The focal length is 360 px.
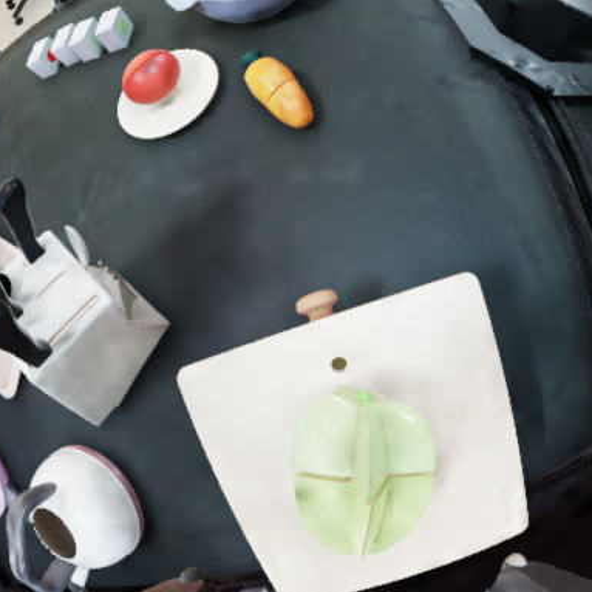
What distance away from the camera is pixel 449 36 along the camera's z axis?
0.866 ft

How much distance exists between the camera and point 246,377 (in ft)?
0.517

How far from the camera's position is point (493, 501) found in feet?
0.464

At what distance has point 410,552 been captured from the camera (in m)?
0.145

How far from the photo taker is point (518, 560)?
0.049 meters

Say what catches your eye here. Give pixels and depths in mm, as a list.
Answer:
- white kettle (68,510): 216 mm
- green toy food (368,428): 104 mm

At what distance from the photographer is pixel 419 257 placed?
0.846ft

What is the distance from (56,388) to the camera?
6.54 inches

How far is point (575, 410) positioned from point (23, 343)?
0.390 m

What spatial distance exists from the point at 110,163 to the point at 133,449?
0.258 m

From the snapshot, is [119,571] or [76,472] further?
[119,571]

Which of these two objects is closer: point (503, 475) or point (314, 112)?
point (503, 475)

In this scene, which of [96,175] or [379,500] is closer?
[379,500]

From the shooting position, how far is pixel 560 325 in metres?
0.242

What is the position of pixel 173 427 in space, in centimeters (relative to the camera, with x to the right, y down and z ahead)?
(-10.4, 10.5, 27.2)

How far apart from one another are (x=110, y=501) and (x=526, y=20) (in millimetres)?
542

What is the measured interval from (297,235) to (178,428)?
0.597 feet

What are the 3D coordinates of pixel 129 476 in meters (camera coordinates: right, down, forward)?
(-0.158, 0.159, 0.276)
